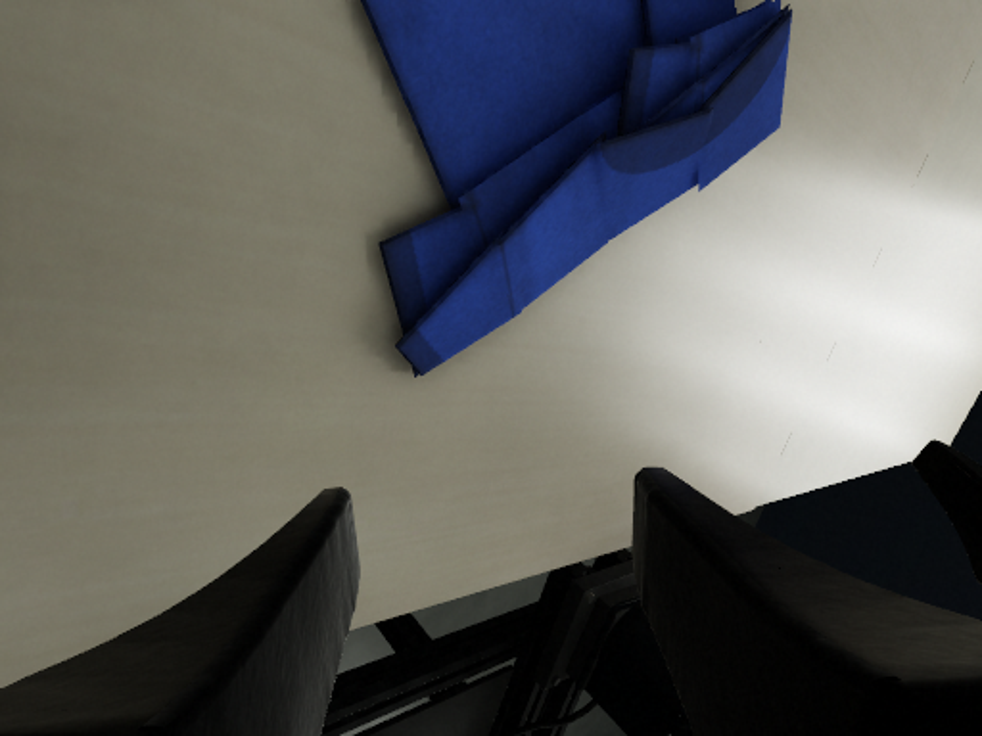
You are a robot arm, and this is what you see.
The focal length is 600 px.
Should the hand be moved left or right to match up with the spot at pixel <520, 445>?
Right.
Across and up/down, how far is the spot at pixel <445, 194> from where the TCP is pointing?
Left 0.013 m, up 0.053 m.
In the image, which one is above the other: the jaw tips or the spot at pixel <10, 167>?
The spot at pixel <10, 167>.
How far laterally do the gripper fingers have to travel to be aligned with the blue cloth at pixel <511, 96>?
Right 0.019 m.
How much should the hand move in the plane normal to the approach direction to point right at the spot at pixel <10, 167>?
Left 0.147 m, up 0.067 m.
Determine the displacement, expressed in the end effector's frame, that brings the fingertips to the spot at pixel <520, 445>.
Right 0.033 m, down 0.120 m, forward 0.274 m.
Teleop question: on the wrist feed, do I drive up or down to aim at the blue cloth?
Up.
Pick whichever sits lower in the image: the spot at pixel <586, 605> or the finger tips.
The spot at pixel <586, 605>.
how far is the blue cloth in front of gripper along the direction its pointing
Around 0.214 m.
